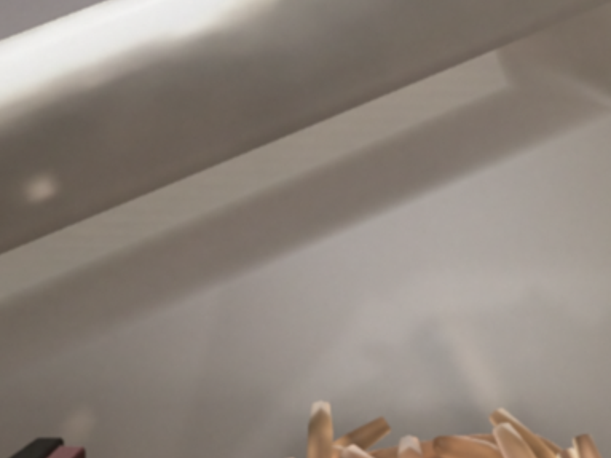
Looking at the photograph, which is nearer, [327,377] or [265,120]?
[327,377]

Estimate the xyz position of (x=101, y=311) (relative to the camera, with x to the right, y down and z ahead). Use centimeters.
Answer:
(-3.2, 1.3, 23.3)

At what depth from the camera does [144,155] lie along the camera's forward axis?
0.243 meters

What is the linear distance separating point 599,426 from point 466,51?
7.1 cm

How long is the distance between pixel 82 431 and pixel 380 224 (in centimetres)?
5.7

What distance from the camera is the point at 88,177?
0.792ft

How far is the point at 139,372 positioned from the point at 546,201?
70mm

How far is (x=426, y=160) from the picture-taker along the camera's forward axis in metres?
0.242

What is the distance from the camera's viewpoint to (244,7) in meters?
0.244

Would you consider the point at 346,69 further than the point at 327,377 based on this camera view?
Yes

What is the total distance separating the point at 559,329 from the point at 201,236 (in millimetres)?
59

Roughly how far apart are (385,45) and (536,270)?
4.8 cm

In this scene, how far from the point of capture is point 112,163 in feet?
0.794

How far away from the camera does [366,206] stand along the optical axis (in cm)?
23.9

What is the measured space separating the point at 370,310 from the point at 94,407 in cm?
4.4

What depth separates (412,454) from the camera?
19.3 cm

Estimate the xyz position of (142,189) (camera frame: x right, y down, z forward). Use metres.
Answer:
(-0.027, -0.007, 0.243)

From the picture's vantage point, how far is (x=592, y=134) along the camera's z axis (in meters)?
0.243

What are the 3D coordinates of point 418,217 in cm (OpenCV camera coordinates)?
(1.8, -0.2, 23.7)

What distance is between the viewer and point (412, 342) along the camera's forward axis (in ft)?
0.745
